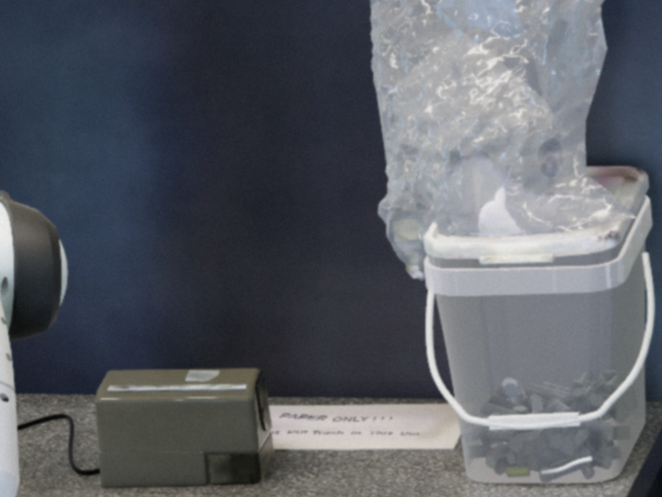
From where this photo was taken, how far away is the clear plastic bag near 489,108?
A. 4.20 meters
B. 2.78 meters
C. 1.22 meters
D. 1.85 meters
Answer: A. 4.20 meters
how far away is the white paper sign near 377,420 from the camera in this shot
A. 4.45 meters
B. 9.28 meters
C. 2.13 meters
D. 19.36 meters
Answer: A. 4.45 meters
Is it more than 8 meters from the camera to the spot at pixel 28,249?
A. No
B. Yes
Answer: A. No
